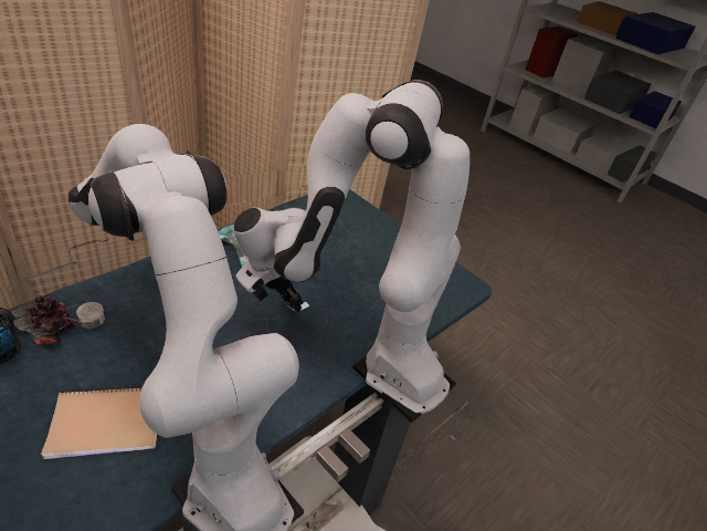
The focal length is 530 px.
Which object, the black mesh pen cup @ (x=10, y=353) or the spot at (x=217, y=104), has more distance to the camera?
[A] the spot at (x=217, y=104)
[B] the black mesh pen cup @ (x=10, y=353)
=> [A] the spot at (x=217, y=104)
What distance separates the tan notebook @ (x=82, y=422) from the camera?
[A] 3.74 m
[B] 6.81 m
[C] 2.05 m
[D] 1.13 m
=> [D] 1.13 m
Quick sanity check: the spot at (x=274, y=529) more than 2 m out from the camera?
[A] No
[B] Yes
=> [A] No
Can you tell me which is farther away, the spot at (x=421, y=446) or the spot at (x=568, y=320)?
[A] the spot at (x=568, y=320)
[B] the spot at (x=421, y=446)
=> [A] the spot at (x=568, y=320)
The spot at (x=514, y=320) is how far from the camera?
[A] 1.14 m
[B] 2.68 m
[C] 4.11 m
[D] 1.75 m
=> [B] 2.68 m
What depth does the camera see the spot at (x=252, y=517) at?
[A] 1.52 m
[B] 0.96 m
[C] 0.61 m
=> [B] 0.96 m
